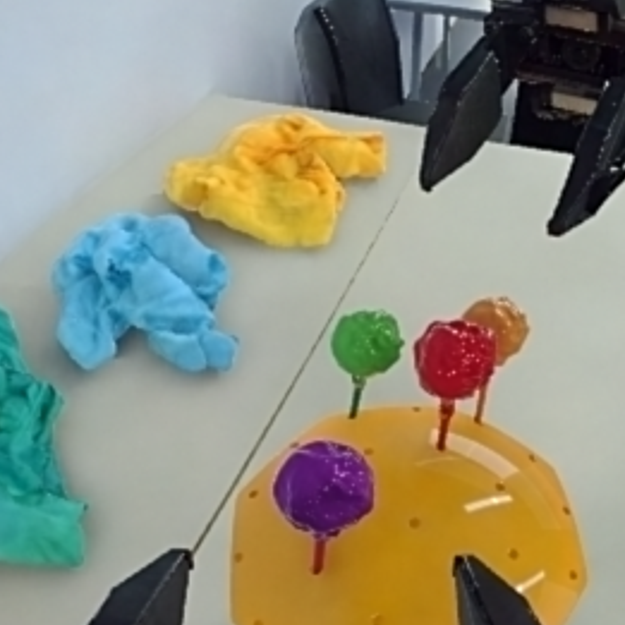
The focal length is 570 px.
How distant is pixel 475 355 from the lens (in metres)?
0.172

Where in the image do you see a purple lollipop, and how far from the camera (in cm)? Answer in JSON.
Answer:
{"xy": [334, 489], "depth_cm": 14.1}

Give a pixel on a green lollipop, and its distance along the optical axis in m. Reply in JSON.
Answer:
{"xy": [355, 343], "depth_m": 0.205}

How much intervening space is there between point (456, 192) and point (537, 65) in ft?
1.789

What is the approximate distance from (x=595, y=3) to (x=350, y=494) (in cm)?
16.3

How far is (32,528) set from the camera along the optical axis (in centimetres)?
38.0

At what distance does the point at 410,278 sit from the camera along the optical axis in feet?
2.011

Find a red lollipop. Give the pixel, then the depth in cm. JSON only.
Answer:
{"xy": [441, 372], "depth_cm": 17.4}

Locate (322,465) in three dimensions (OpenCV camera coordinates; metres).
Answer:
(0.002, 0.040, 0.144)

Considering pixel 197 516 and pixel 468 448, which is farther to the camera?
pixel 197 516

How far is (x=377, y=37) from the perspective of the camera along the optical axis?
1.279 metres

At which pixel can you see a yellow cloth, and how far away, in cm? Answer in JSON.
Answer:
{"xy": [264, 164], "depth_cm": 66.6}

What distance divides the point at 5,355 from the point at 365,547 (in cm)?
42.4

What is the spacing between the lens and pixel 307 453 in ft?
0.483

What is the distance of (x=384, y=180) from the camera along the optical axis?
74.7cm

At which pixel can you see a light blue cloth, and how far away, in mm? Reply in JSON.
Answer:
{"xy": [149, 283], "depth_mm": 538}

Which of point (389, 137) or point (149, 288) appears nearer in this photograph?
point (149, 288)

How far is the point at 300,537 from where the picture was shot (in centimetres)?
20.8

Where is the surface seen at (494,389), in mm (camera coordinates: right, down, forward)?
(164, 75, 503)

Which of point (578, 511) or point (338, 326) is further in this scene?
point (578, 511)

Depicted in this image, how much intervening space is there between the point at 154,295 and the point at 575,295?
1.440ft

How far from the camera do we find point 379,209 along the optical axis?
0.703 meters
